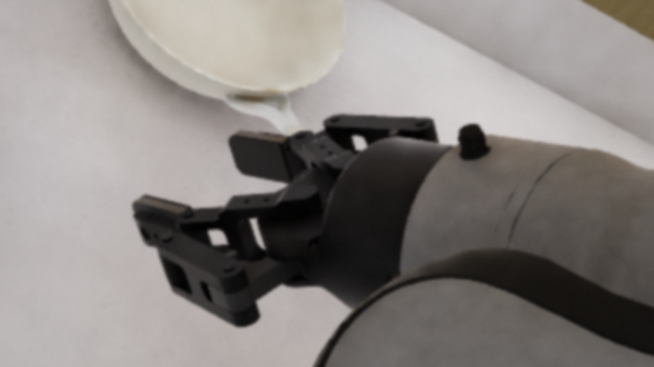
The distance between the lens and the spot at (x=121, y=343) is 69.1 centimeters.
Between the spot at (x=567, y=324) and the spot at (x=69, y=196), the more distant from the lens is the spot at (x=69, y=196).
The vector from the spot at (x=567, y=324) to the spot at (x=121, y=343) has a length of 40.7 centimeters.
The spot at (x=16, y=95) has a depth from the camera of 74.1 centimeters.
